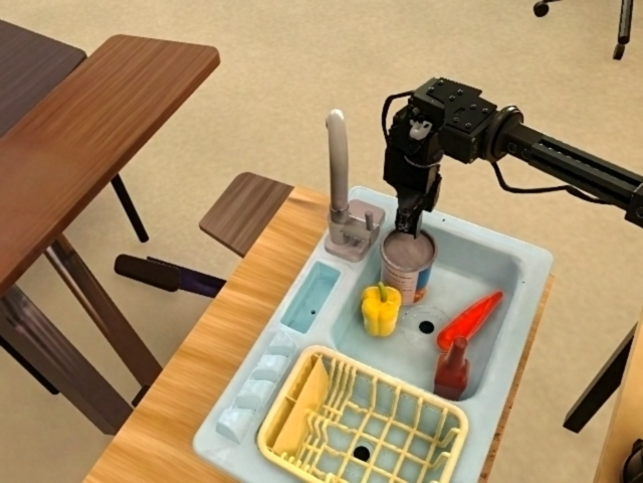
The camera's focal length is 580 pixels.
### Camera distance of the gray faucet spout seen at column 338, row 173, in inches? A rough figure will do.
24

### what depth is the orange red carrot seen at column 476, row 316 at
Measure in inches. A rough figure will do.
27

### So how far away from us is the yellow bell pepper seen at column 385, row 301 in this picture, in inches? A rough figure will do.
26

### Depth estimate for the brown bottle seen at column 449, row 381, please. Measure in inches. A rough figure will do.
24

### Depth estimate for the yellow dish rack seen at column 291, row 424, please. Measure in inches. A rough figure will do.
23

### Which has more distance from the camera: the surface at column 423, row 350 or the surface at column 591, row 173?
surface at column 423, row 350

